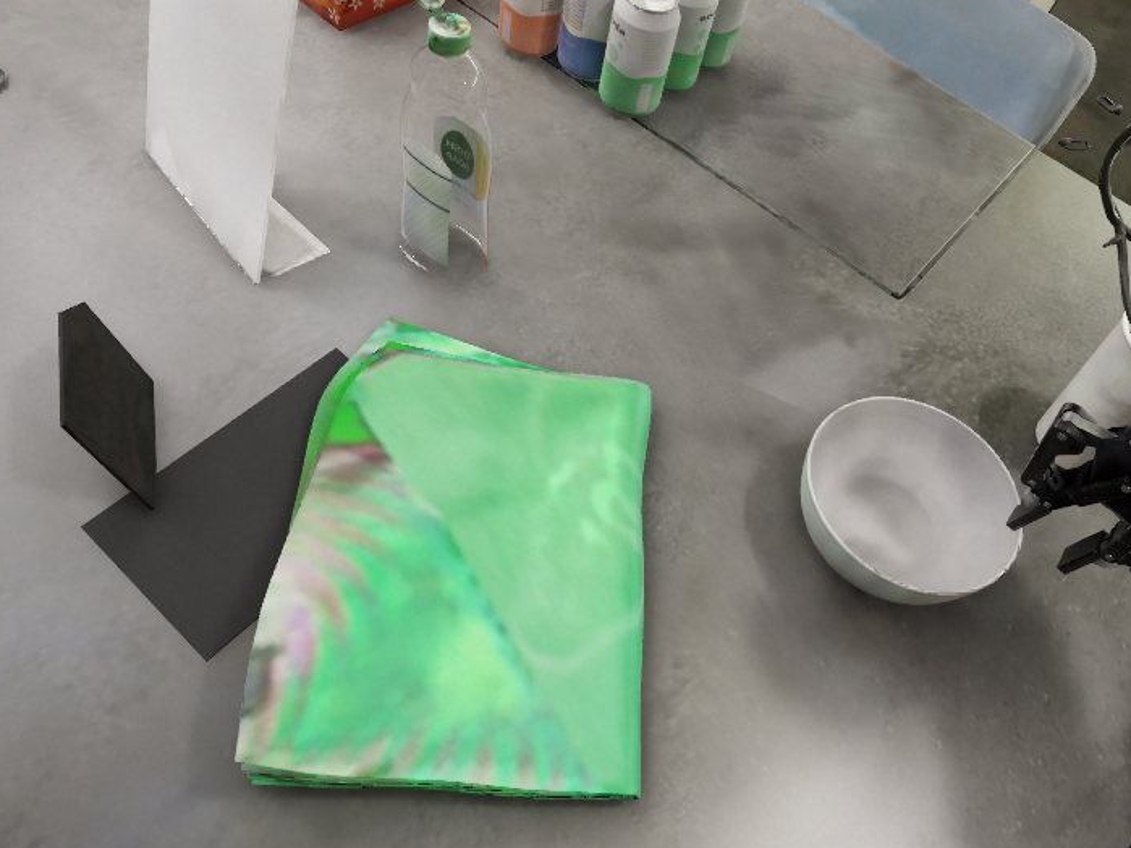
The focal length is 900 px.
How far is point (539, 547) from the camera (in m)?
0.630
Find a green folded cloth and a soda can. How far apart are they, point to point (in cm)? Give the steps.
Green folded cloth: pixel (455, 656), depth ~ 57.3 cm
Soda can: pixel (652, 7), depth ~ 86.4 cm
Gap across the image ~ 57.0 cm
Depth gap = 86.4 - 57.3 = 29.1 cm
Total distance = sqrt(gap across the image**2 + depth gap**2) = sqrt(57.0**2 + 29.1**2) = 64.0 cm
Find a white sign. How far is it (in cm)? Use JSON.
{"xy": [209, 151], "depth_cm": 72.6}
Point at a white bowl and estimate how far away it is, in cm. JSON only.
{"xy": [897, 541], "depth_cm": 72.1}
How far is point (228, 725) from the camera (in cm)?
56.2
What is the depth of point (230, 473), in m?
0.651
